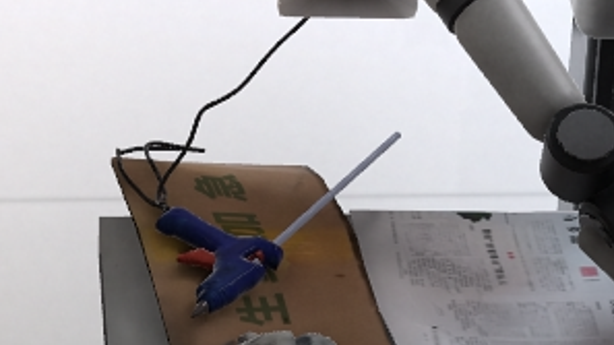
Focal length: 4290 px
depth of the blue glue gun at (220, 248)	3.60 meters
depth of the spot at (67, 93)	5.27 meters
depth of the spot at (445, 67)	5.35 meters
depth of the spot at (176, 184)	3.71 meters
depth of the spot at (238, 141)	5.19 meters
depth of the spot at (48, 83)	5.28 meters
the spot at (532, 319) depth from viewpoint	3.61 meters
